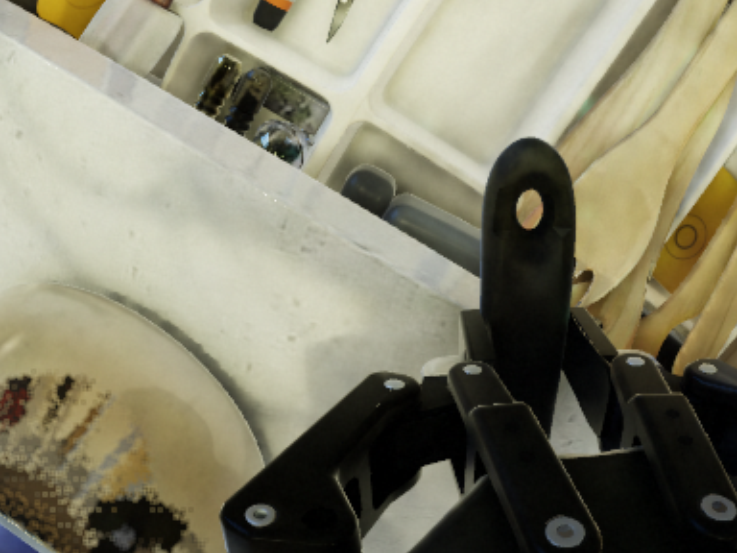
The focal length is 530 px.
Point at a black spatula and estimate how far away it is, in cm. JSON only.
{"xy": [509, 260], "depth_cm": 14.5}
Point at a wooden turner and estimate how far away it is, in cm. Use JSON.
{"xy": [645, 79], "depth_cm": 26.1}
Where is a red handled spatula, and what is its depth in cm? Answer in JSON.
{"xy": [141, 29], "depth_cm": 22.2}
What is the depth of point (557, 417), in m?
0.195
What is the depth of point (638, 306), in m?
0.286
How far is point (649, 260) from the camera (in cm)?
28.1
